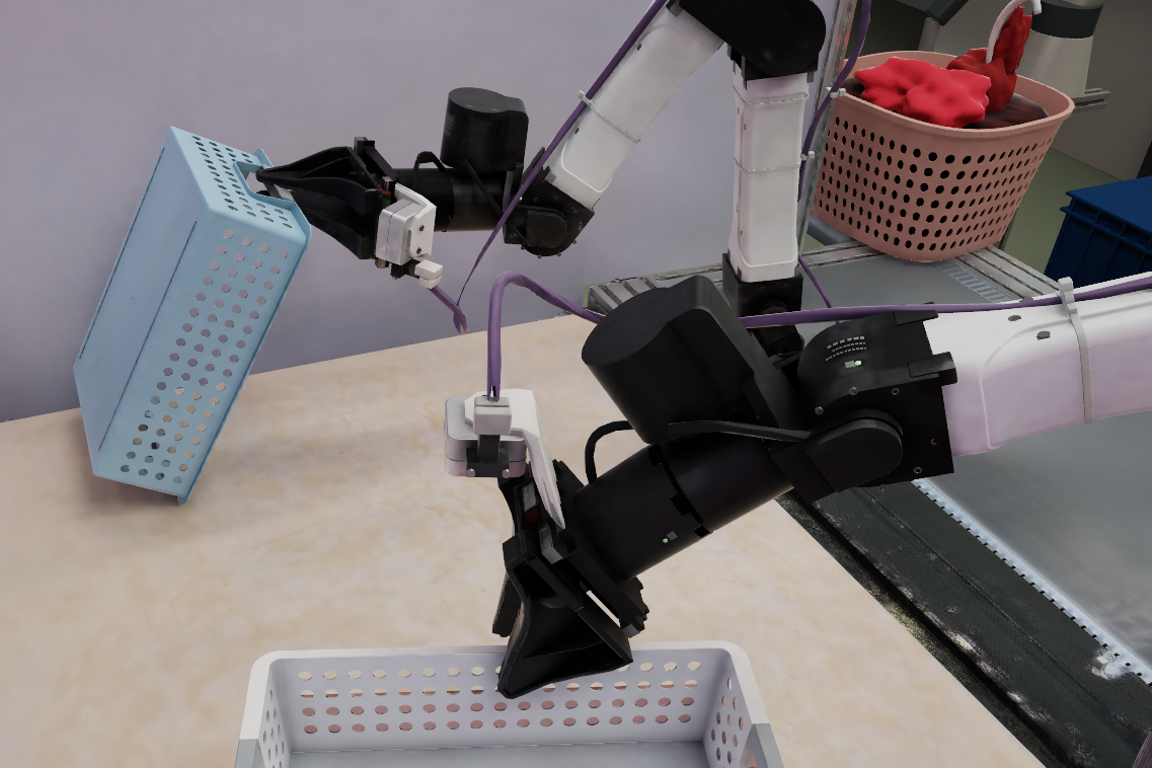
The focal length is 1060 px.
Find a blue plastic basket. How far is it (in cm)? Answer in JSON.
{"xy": [127, 379], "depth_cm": 90.6}
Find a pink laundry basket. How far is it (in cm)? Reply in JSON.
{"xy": [923, 139], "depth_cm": 131.2}
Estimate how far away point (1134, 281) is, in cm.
47.6
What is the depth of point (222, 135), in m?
1.066
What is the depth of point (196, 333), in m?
0.883
